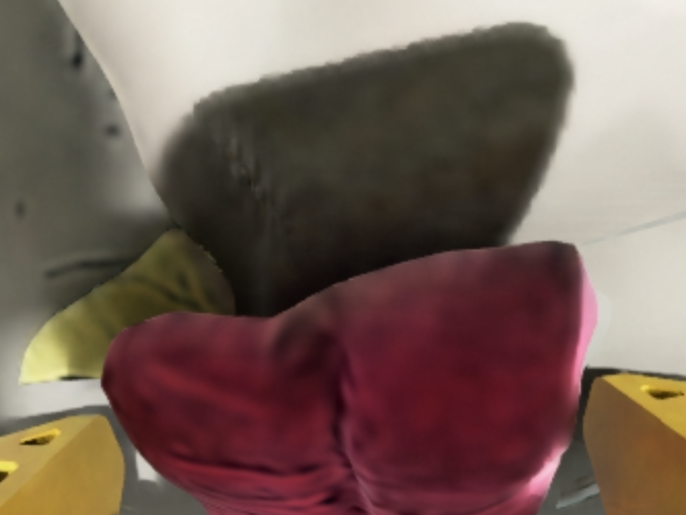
**how far the surface at 330,182 from the surface at 124,272**
Approximately 3.8 cm.

**Distance of the surface at 213,108 from camera < 13 cm?**
Yes.

**For this photo, is the surface at 5,260 or the surface at 330,182 closer to the camera?**
The surface at 330,182.

**Find the real distance, not the image one, between the surface at 5,260 and the surface at 52,445.**
Approximately 3.1 cm.

**Is the separation between the surface at 52,445 and the camera under 5 cm?**
No.

**Could you estimate how far the surface at 124,272 is from the camera?**
Approximately 8.2 cm.

